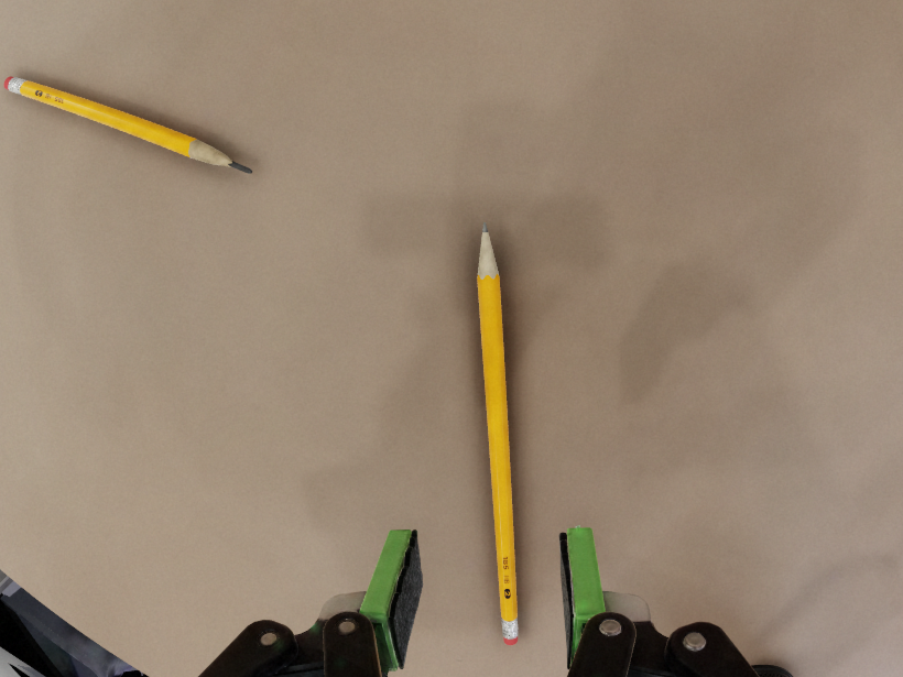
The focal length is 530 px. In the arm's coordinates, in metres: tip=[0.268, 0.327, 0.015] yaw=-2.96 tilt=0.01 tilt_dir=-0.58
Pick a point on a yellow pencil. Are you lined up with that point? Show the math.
Yellow pencil: at (507, 558)
Where the gripper would land: (496, 484)
Error right in the image ≈ 0.003 m
Error up in the image ≈ -0.036 m
Image right, in the arm's axes = (cos(yaw), sin(yaw)) = (cos(-2.96), sin(-2.96)) = (-0.984, -0.181)
Image up, in the arm's axes = (-sin(yaw), cos(yaw)) = (0.181, -0.984)
Move = error right × image right + error up × image up = 0.003 × (-0.984, -0.181) + (-0.036) × (0.181, -0.984) = (-0.009, 0.035) m
Goal = tip + move = (0.268, 0.327) + (-0.009, 0.035) = (0.259, 0.362) m
Distance to move = √((-0.009)² + 0.035²) = 0.036 m
Lined up (within 0.02 m)? 0.036 ≥ 0.02, so no
